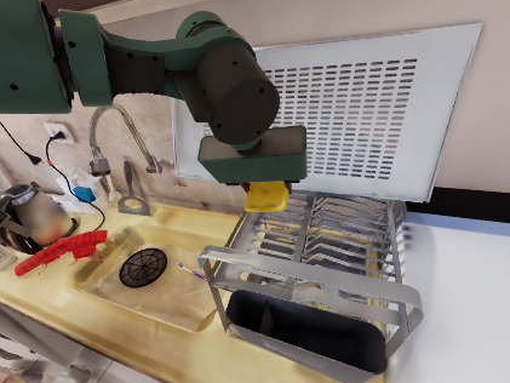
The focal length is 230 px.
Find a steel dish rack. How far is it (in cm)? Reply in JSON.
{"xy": [339, 279], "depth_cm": 29.2}
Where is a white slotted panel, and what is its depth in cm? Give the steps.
Location: (430, 118)
Edge pixels: (367, 36), (385, 198)
Size in pixels = sqrt((385 - 367)^2 + (198 - 36)^2) = 163 px
Physical size: about 30.9 cm
Depth = focal length * physical size / size in pixels = 230 * 30.9 / 163 = 43.6 cm
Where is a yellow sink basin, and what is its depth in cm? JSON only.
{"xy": [121, 232], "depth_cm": 91.9}
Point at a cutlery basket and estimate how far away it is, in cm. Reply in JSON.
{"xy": [347, 337], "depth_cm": 36.9}
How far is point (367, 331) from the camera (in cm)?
32.3
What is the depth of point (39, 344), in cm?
108.1
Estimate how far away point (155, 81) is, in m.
0.165
